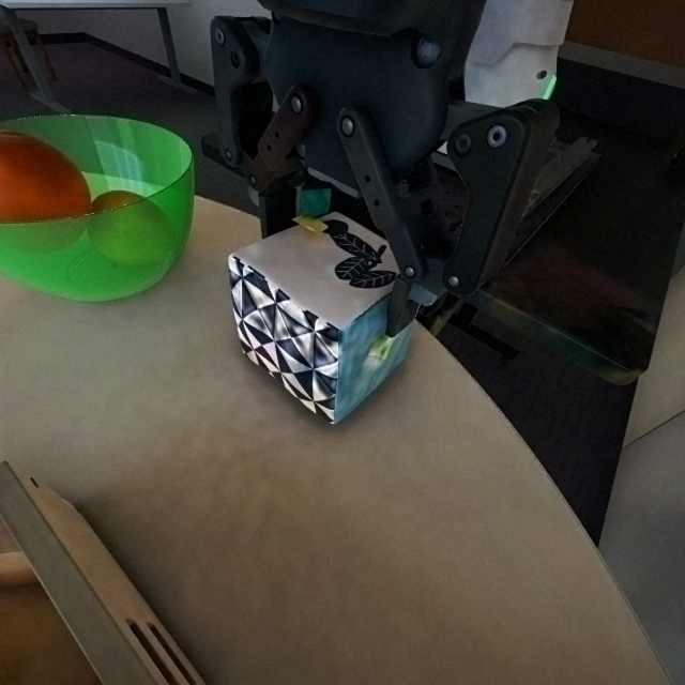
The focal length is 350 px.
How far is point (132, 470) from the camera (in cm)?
18.0
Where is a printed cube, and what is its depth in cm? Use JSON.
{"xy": [335, 321], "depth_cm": 14.9}
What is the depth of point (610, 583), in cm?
16.9
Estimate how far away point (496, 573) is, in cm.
16.7
